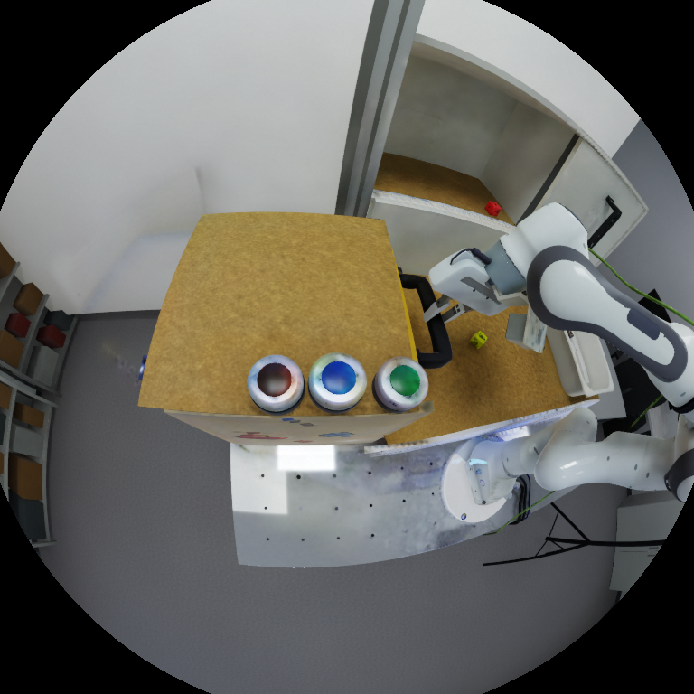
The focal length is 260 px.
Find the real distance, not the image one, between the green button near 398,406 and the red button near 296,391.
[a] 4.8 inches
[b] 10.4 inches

[a] 4.8 inches

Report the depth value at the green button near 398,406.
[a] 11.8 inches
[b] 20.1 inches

[a] 11.8 inches

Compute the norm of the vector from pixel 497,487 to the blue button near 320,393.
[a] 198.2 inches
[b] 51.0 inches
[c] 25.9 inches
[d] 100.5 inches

[c] 25.9 inches

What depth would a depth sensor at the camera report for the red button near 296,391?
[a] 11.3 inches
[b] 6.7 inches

[a] 11.3 inches

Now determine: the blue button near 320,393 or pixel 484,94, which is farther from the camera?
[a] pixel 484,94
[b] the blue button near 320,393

[a] pixel 484,94

